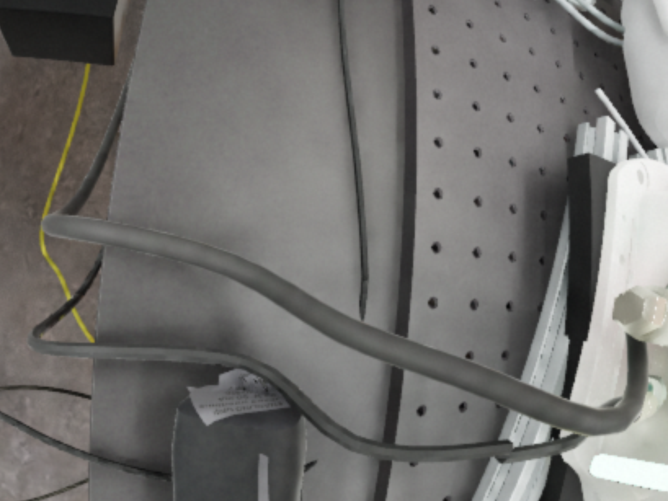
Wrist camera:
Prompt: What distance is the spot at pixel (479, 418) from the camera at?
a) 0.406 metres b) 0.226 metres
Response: b

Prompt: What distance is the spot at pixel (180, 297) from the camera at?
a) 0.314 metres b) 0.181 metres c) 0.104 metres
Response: b

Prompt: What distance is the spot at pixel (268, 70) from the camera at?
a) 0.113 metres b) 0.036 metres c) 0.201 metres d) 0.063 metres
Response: c

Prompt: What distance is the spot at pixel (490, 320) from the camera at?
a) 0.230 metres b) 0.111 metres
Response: a

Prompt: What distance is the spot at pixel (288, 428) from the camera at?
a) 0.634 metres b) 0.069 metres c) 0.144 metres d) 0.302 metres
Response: c

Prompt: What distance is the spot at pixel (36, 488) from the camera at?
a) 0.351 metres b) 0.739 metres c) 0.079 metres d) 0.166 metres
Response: b

